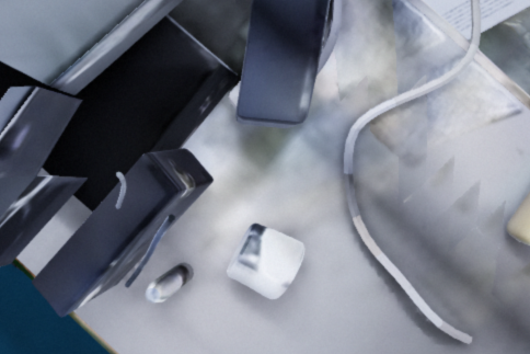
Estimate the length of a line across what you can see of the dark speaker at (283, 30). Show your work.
Real size ≈ 5.0 cm
Edge pixels: (248, 26), (323, 36)
Size in the image = √((323 − 248)² + (36 − 26)²) = 76 px
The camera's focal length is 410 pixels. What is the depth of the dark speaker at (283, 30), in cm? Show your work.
Distance from the camera = focal length × real size ÷ size in the image = 410 × 5.0 ÷ 76 = 27.0 cm
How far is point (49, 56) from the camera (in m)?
0.252
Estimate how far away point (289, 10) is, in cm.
26.4
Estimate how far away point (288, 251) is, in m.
0.319
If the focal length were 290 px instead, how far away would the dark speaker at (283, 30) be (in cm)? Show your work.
Distance from the camera = focal length × real size ÷ size in the image = 290 × 5.0 ÷ 76 = 19.1 cm
